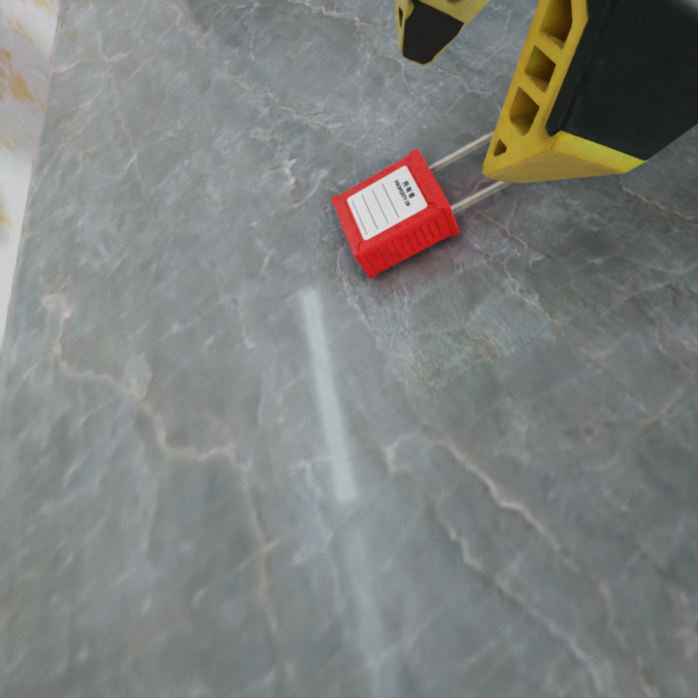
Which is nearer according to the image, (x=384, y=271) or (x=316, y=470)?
(x=316, y=470)

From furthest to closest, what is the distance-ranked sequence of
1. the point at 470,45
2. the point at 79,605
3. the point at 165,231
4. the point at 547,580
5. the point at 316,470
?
the point at 165,231 > the point at 470,45 > the point at 79,605 > the point at 316,470 > the point at 547,580

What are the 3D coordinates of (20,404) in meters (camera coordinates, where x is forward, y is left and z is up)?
(0.291, 0.193, -0.033)

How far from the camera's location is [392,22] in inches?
11.36

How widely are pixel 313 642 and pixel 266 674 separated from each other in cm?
2.2

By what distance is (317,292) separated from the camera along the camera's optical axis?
0.772 ft

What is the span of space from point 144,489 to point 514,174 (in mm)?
206

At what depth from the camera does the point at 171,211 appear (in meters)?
0.304

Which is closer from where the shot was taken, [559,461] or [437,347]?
[559,461]

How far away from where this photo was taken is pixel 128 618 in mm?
209

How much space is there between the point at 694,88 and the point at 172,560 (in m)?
0.239

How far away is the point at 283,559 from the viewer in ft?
0.631

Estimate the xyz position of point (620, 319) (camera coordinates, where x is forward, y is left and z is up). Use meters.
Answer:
(0.177, -0.097, 0.011)

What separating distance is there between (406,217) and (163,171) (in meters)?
0.197

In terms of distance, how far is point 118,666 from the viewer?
0.203m

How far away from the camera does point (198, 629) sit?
0.195m

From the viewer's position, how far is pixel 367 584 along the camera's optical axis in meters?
0.177
